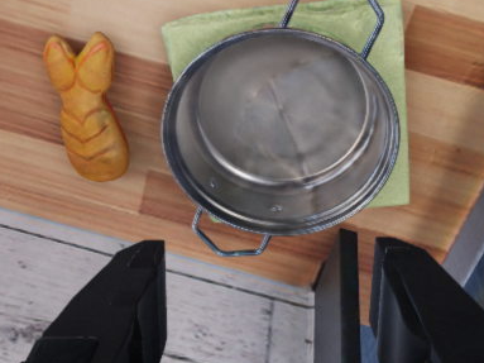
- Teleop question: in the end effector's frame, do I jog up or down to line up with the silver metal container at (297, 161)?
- down
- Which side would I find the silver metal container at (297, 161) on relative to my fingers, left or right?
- right
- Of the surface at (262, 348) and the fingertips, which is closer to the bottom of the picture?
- the surface at (262, 348)
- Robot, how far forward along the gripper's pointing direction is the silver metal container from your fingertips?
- 14.6 centimetres
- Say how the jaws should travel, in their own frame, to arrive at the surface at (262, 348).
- 0.1 centimetres to the right; 11.9 centimetres down; 11.8 centimetres forward
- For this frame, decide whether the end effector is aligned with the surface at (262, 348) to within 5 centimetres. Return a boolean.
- false
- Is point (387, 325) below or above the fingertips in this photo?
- below
